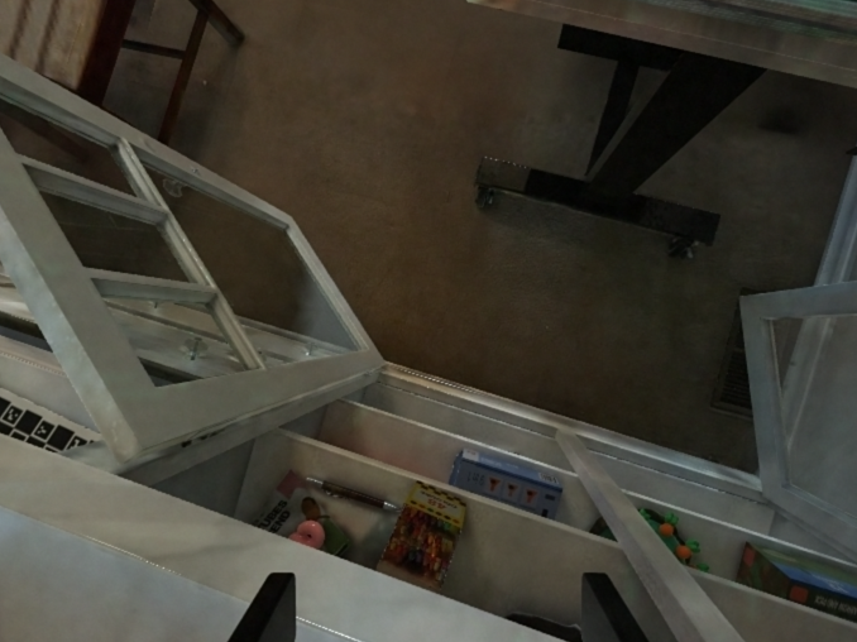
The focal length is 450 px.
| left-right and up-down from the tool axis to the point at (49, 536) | 21.4 cm to the left, 4.1 cm down. |
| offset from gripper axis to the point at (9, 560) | 23.9 cm to the left, 5.5 cm down. |
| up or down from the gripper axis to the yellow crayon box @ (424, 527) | Down. |
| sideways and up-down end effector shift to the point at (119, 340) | 29.0 cm to the left, 5.2 cm up. |
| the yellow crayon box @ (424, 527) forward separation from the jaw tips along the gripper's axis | 37.3 cm. |
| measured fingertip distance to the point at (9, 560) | 26.5 cm. |
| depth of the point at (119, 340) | 41.0 cm. |
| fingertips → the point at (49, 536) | 23.9 cm. |
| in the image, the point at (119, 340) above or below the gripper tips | Above. |
